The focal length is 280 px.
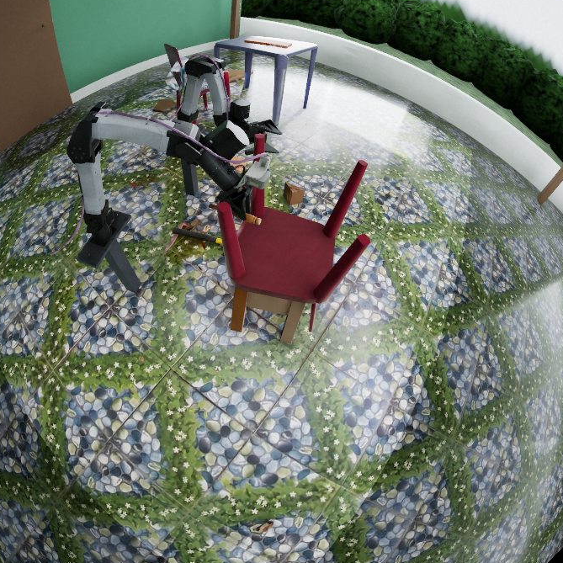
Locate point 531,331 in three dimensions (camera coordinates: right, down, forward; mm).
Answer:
(1641, 345, 1277)

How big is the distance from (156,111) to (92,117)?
1.907 metres

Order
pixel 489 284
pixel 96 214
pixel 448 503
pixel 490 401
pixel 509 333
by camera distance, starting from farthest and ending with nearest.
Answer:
pixel 489 284 > pixel 509 333 > pixel 490 401 > pixel 448 503 > pixel 96 214

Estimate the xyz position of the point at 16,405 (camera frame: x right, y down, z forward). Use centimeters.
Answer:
(-114.1, 55.9, 71.9)

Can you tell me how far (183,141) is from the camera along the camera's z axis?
19.59 inches

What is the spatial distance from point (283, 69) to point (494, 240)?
6.378 feet

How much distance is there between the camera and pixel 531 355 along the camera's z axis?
118.9cm

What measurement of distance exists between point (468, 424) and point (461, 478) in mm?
262

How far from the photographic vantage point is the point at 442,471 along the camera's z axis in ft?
2.820

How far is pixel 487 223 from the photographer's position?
67.11 inches

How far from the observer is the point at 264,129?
85.4 cm

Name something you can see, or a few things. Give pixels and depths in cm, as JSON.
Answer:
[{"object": "red seat", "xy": [280, 265], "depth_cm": 76.3}, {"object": "blue-grey table", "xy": [278, 60], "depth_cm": 143.1}]

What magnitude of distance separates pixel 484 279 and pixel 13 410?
102.05 inches

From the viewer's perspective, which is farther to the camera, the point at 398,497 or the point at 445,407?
the point at 445,407

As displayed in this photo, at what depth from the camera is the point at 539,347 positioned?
1223 mm

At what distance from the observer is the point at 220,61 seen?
75.6 cm

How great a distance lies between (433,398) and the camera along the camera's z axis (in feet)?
3.366

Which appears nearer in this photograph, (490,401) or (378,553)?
(378,553)
